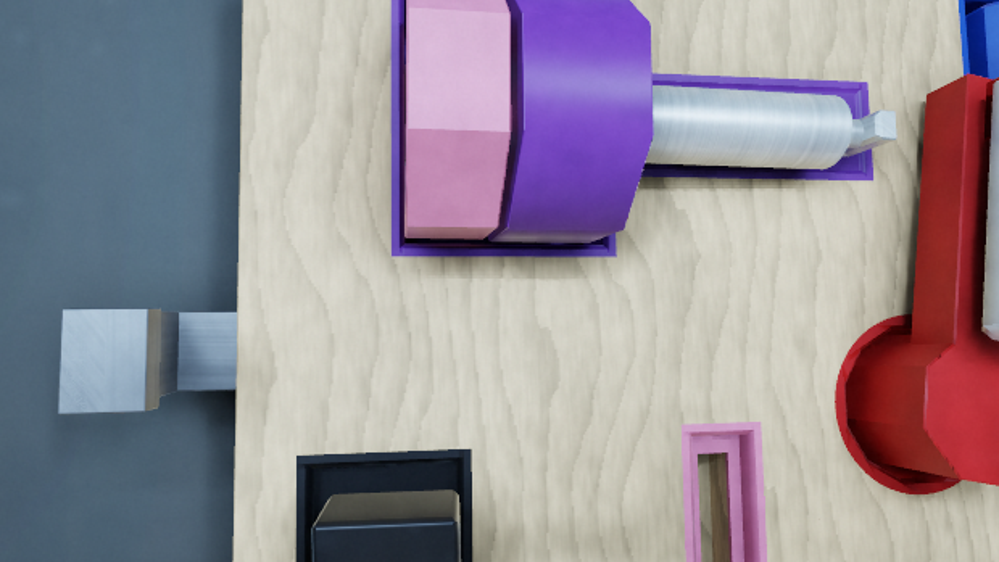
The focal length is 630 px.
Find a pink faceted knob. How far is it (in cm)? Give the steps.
Pixel: (476, 26)
Opposite edges: (406, 104), (510, 105)
Span in pixels = √((510 - 406)² + (105 - 104)²) = 104 px
Physical span ≈ 1.5 cm
Distance from the camera = focal length · physical span / span in pixels = 630 · 1.5 / 104 = 9.1 cm
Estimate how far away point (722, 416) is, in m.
0.121
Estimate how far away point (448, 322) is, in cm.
11.6
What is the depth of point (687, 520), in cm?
11.9
